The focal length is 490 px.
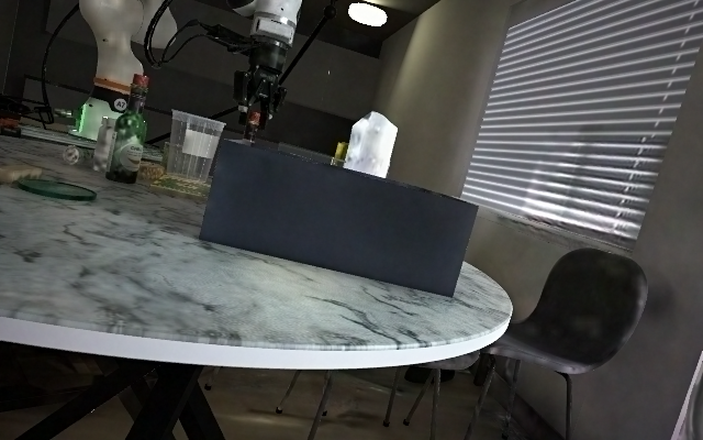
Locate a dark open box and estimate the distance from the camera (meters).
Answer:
(431,232), 0.573 meters

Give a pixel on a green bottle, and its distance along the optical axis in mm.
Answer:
(119, 169), 794 mm

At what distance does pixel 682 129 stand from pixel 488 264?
3.817 feet

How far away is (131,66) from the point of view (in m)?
1.285

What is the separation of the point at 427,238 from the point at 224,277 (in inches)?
9.74

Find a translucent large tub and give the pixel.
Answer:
(187,152)

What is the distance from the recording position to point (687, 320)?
1433 mm

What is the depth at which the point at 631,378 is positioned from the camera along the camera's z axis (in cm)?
157.3

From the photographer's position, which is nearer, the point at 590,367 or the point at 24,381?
the point at 24,381

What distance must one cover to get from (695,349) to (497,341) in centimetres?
55.4

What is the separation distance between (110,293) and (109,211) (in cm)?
27.6

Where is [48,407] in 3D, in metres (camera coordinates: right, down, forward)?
(-0.849, 0.525, 1.370)

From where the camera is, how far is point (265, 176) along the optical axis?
544mm

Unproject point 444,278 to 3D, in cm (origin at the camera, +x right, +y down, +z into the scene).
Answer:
(11.1, 7.0, 58.4)

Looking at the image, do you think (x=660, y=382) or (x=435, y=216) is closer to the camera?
(x=435, y=216)

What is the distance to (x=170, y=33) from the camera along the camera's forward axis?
4.434 ft

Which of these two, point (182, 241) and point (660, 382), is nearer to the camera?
point (182, 241)

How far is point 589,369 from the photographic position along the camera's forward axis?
144.5cm

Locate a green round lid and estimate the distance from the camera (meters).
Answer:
(58, 187), 0.611 meters

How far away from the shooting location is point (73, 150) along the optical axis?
0.850 m

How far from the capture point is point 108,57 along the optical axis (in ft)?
4.136

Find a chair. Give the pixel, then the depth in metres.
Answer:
(598, 295), 1.594 metres
